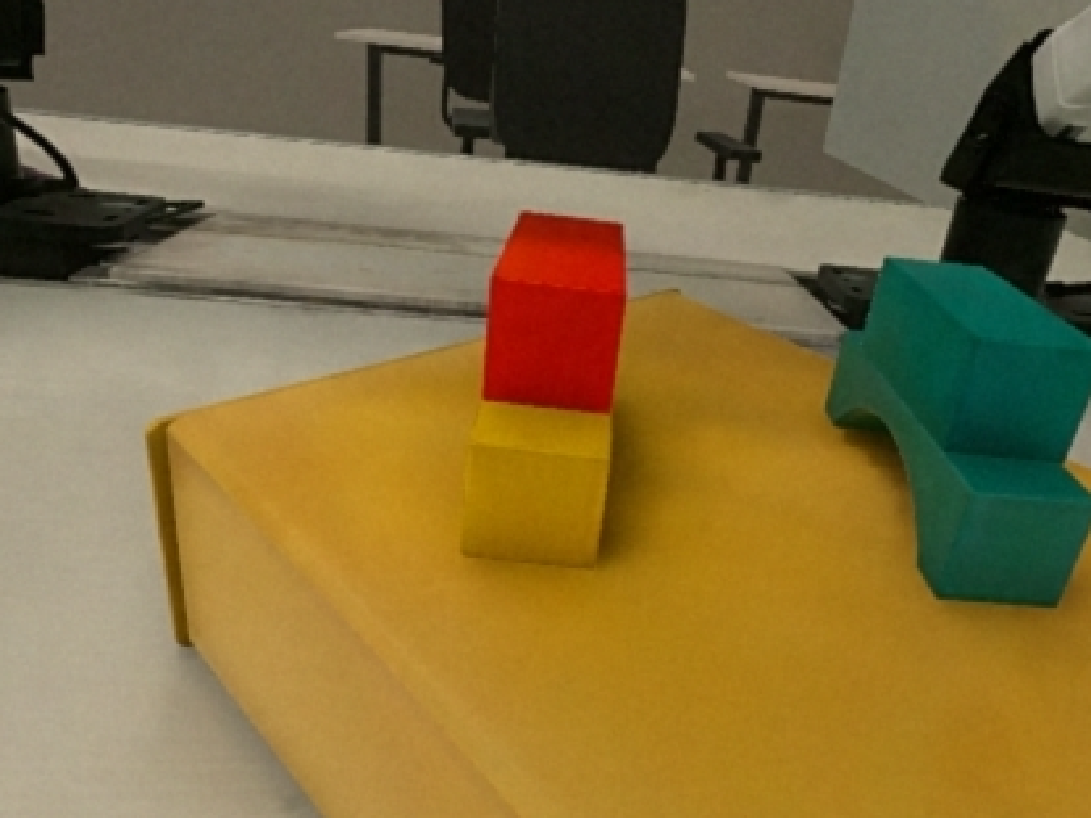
[INFO] the red rectangular block at (574, 353) span across: 1.0 in
[INFO] width of the teal block at (1034, 406): 2.1 in
[INFO] distance from the red rectangular block at (574, 353) to the yellow arch block at (529, 448): 0.8 in
[INFO] the teal block at (1034, 406) camera range: 5.8 in
[INFO] the yellow arch block at (529, 448) width across: 1.0 in
